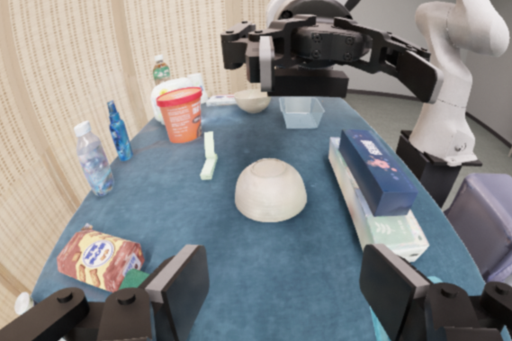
To be level with the dark blue long box at (x=390, y=190), the gripper must still advance 0.16 m.
Seen from the gripper's frame, the fingertips reach the clear plastic bottle at (x=91, y=159) by moving 0.34 m left, 0.05 m up and 0.26 m forward.
In the pointing direction, the distance still to close between the jaws and the spot at pixel (x=118, y=286) is 0.11 m.
For the fingers to line up with the dark blue long box at (x=390, y=190), the hand should shift 0.13 m right.
Measured from the fingertips in the gripper frame, the spot at pixel (x=350, y=33) lies 0.05 m right, 0.13 m up and 0.06 m forward.
Along the gripper's pointing direction, the spot at pixel (x=228, y=33) lies ahead of the fingertips by 0.05 m.
